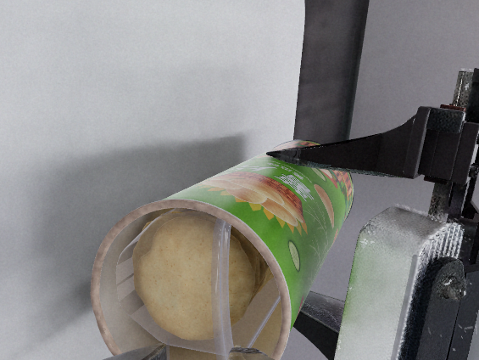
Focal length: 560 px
How much left-right adjustment before the fingers are lined up with the point at 473,346? Use inches.
Right: 3.5 inches
Sideways, where's the point at 96,6 compared to the fingertips? Use inches.
Left: 1.7 inches
Tell me how much farther the gripper must advance to line up with the point at 96,6. Use inches.
3.6 inches
What forward distance along the approach axis separates the fingertips from the point at 473,346? Use inches.
1.8 inches
